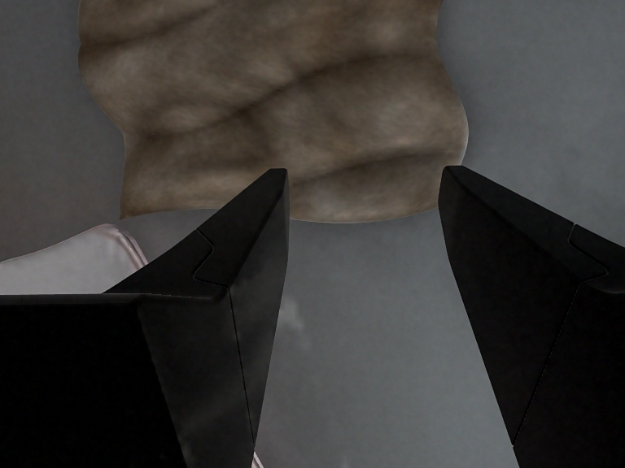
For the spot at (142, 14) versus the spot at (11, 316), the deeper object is the spot at (142, 14).
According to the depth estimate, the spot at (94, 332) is 38mm from the camera.
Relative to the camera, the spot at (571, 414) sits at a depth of 65mm.
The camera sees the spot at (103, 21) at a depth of 175mm.
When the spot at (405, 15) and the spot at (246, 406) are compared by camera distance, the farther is the spot at (405, 15).
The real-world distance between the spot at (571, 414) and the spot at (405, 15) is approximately 136mm.
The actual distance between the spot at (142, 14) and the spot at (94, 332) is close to 164mm.
